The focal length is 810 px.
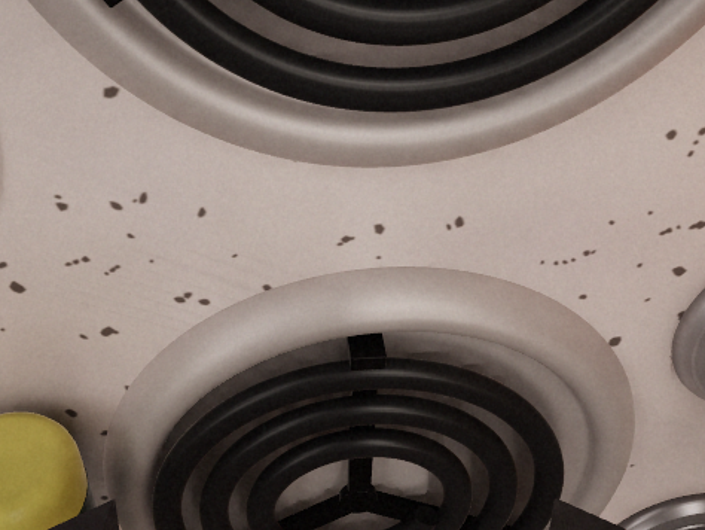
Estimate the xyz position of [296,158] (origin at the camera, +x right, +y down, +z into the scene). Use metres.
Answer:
(-0.010, -0.019, 0.148)

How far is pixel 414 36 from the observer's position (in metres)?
0.128

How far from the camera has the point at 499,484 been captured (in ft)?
0.674

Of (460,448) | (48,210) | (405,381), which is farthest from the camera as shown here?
(460,448)

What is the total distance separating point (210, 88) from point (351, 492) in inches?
4.57

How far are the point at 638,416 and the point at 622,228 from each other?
0.213 ft

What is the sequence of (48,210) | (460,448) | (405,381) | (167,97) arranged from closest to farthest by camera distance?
1. (167,97)
2. (48,210)
3. (405,381)
4. (460,448)

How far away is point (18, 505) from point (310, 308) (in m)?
0.073

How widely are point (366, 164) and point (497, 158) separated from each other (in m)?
0.029

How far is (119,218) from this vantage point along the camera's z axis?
15.9 centimetres

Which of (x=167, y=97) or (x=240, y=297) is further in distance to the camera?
(x=240, y=297)

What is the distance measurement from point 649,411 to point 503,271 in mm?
68

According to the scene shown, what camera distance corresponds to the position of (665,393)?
0.697 ft

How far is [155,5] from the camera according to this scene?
0.392 feet

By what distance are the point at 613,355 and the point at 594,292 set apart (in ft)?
0.066

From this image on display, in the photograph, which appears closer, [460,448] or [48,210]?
[48,210]

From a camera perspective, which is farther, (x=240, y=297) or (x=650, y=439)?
(x=650, y=439)

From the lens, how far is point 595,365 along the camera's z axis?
191 mm

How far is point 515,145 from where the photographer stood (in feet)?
0.524

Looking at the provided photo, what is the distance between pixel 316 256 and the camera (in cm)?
17.1

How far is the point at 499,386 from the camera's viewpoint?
0.609 ft

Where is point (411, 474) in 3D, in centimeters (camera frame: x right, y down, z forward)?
(1.6, 5.6, 21.7)

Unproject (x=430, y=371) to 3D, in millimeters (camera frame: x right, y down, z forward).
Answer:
(17, 23, 178)
